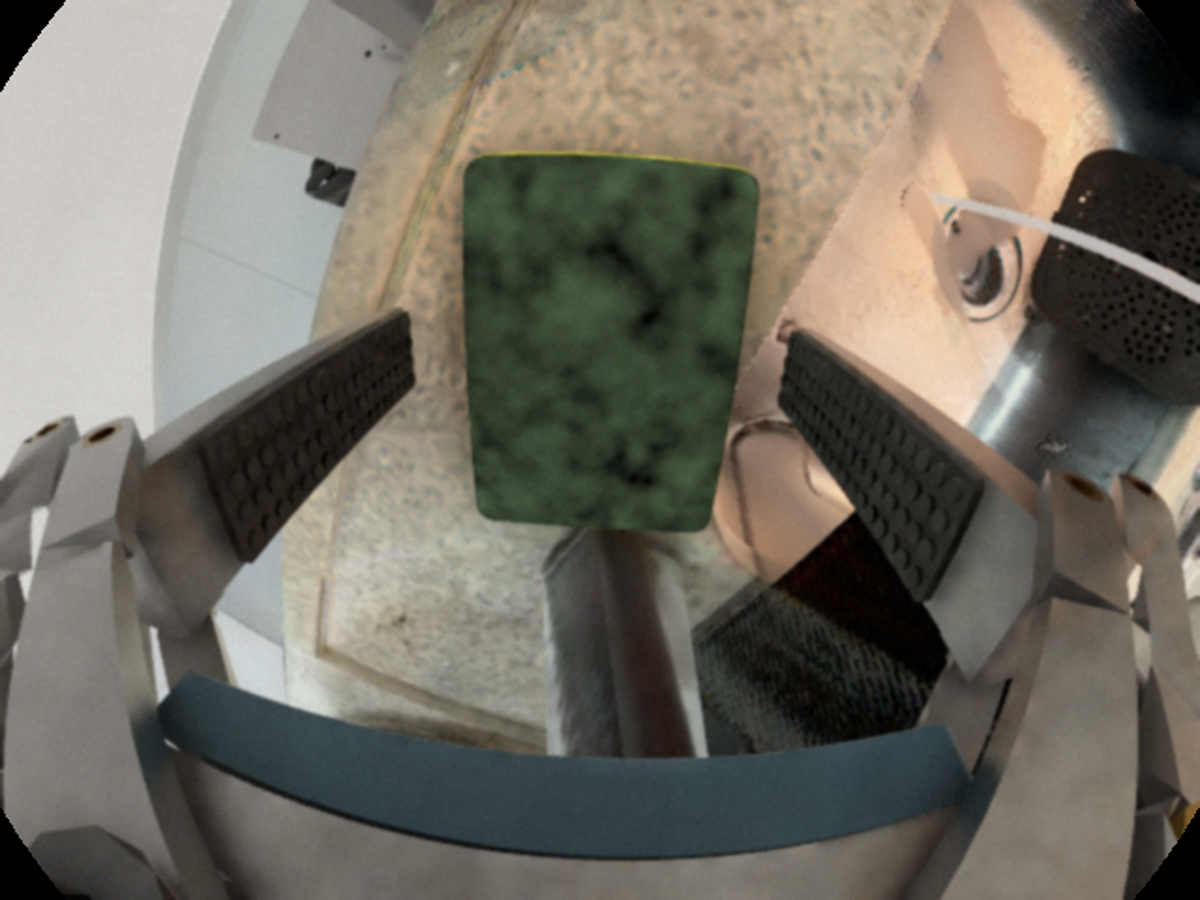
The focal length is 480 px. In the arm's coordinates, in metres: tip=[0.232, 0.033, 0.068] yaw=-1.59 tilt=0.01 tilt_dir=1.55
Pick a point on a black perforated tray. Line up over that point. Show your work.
Black perforated tray: at (1045, 291)
Where the gripper would land: (599, 332)
Error right in the picture: about 0.331 m
Error up in the picture: about 0.045 m
Picture right, in the arm's axes = (cos(yaw), sin(yaw)) = (cos(-1.59), sin(-1.59)) = (-0.019, -1.000)
Picture up, in the arm's axes = (-sin(yaw), cos(yaw)) = (1.000, -0.019)
Move = error right * picture right + error up * picture up = 0.331 * (-0.019, -1.000) + 0.045 * (1.000, -0.019) = (0.039, -0.332) m
Target = tip + move = (0.232, 0.033) + (0.039, -0.332) = (0.271, -0.299) m
Length of the move = sqrt(0.039^2 + (-0.332)^2) = 0.334 m
Lined up to begin with (within 0.02 m)? 0.334 >= 0.02, so no
